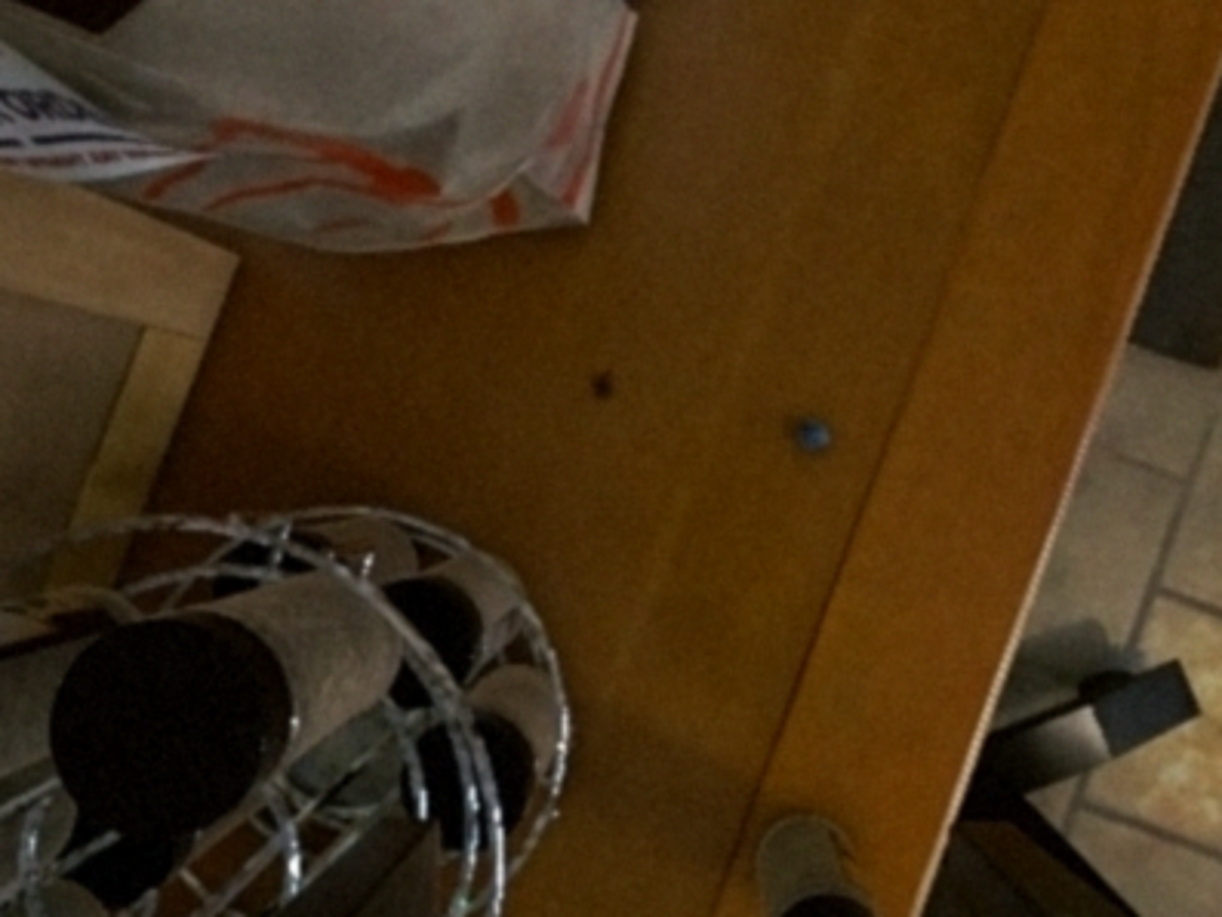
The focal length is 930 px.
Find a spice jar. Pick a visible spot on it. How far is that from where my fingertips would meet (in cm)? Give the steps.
Where the fingertips would meet: pixel (693, 896), depth ≈ 11.4 cm
Spice jar: pixel (814, 869), depth ≈ 35.4 cm
Forward = object depth − fingertip depth = 35.4 − 11.4 = 24.0 cm
Right of the fingertips ≈ 5.2 cm
Down from the fingertips ≈ 10.9 cm
Total distance = √(forward² + right² + down²) = √(24.0² + 5.2² + 10.9²) = 26.9 cm
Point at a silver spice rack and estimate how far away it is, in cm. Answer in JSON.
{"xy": [373, 740], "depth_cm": 40.8}
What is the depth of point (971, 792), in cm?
103.4
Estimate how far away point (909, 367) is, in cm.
41.4
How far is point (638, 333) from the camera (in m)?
0.42
